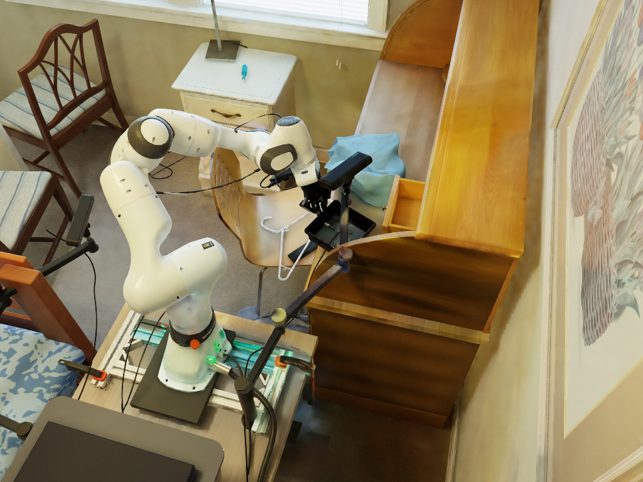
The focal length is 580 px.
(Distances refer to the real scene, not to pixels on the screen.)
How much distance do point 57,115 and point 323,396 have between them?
1.739 m

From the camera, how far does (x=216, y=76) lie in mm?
2555

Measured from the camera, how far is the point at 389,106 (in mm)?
2297

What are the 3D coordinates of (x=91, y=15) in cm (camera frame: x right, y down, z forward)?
(-111.5, -109.6, 281.0)

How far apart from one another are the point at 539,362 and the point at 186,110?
6.554 ft

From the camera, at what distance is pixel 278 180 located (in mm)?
1774

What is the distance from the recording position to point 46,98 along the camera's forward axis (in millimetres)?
2849

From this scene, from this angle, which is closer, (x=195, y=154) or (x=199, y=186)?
(x=195, y=154)

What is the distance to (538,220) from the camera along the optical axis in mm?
1487

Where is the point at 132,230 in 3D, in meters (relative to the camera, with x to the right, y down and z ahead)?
(-0.433, -0.025, 1.326)

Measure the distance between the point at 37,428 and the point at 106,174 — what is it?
60.8 cm

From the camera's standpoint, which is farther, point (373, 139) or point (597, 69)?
point (373, 139)

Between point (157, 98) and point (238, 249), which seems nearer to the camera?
point (238, 249)

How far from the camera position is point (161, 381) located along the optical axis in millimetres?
1563

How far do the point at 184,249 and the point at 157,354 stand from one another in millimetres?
418

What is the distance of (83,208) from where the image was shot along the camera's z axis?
1.653 m

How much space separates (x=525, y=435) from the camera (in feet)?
3.899
